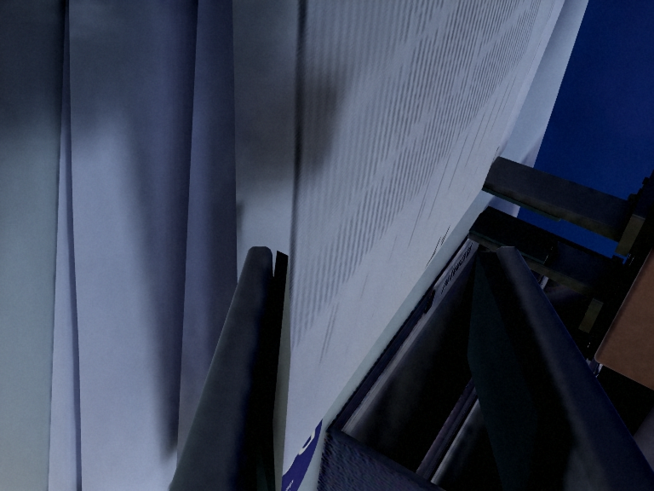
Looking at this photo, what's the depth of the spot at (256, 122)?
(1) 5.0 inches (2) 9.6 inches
(1) 5.0 inches
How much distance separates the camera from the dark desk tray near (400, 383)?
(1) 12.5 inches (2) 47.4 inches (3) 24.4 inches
(3) 24.4 inches
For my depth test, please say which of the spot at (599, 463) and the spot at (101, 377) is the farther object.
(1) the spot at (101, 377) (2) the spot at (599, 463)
(1) the spot at (101, 377)
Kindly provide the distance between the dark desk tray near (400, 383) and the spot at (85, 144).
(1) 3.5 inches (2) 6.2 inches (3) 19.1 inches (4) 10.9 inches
(3) 19.1 inches
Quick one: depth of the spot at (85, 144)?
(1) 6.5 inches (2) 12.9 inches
(1) 6.5 inches
